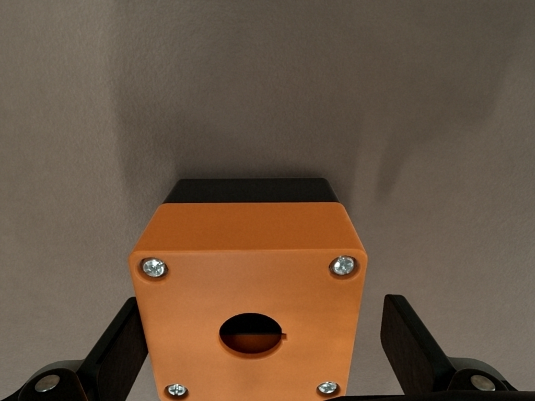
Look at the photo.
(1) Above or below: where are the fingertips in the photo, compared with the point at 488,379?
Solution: Above
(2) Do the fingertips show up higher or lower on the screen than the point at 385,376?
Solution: Higher
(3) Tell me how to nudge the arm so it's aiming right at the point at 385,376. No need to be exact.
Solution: 3 in right / 4 in down
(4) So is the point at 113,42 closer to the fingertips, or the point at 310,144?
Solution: The point at 310,144
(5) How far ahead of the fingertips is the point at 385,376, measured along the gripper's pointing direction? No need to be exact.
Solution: ~2 in
